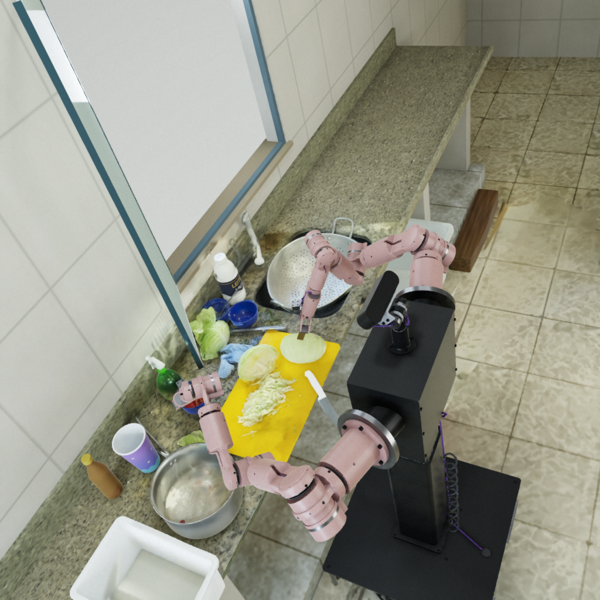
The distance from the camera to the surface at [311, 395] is one hundred ninety-eight centimetres.
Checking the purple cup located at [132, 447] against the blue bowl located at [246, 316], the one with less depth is the purple cup.
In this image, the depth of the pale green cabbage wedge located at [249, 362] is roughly two hundred three centimetres.
